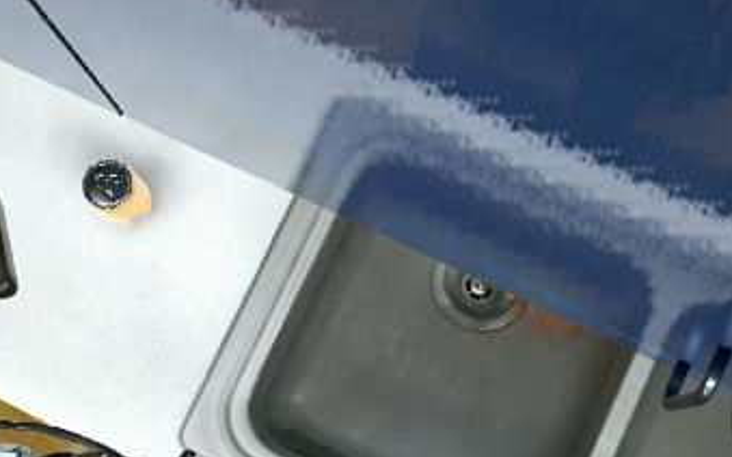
Q1. Depth estimate for the orange can at column 106, row 177, please. A rough figure will do. Tell me briefly.
A1. 138 cm, roughly.

Q2. Determine whether point column 635, row 285 or point column 353, row 197 is closer to the camera. Tell me briefly.
A2. Point column 635, row 285, it seems.

Q3. Where along the depth axis is point column 288, row 126, counting from the camera? A rough figure will do. Tell me briefly.
A3. Roughly 68 cm.

Q4. Work out how far point column 227, row 270 is from the camera's viewpoint. A rough figure will do. Tell me briefly.
A4. 146 cm.

Q5. Give me the range from the camera to point column 357, row 343. A rough figure will do. Tell me briefly.
A5. 157 cm, roughly.

Q6. Compare the depth of point column 275, row 48 and point column 694, row 54. Which is farther? Answer in a sentence.
A6. That would be point column 275, row 48.

Q7. How far are point column 357, row 343 and the orange can at column 106, row 177 from each other? A rough figure will do. Answer in a sentence.
A7. I get 38 cm.

